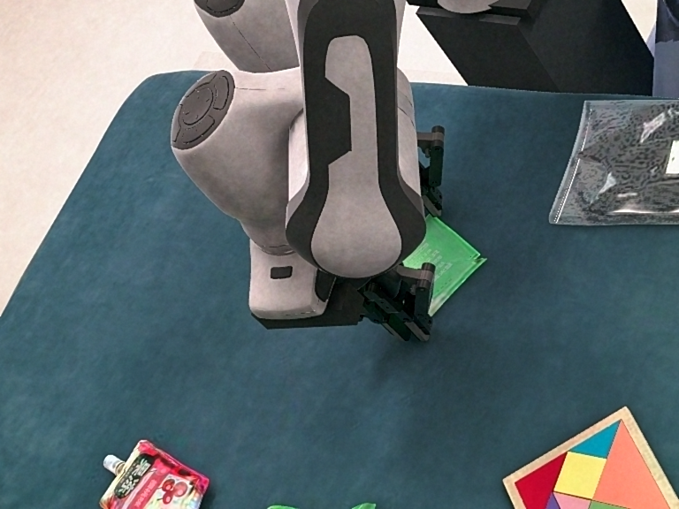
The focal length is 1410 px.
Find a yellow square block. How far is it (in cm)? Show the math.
Position in the image: (581, 470)
Edges: (572, 496), (587, 455)
Apparent size = sqrt((587 - 572)^2 + (496 - 455)^2) = 44 px
Physical size ≈ 3.6 cm
Distance from the camera = focal length * physical size / apparent size = 1410 * 3.6 / 44 = 115.4 cm
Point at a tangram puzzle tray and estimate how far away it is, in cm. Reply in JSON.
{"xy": [651, 459], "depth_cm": 110.0}
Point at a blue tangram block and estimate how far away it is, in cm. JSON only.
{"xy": [603, 439], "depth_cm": 113.2}
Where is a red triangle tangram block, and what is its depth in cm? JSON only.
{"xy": [540, 491], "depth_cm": 113.6}
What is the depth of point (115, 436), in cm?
143.6
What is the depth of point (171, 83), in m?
1.72
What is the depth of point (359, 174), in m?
0.95
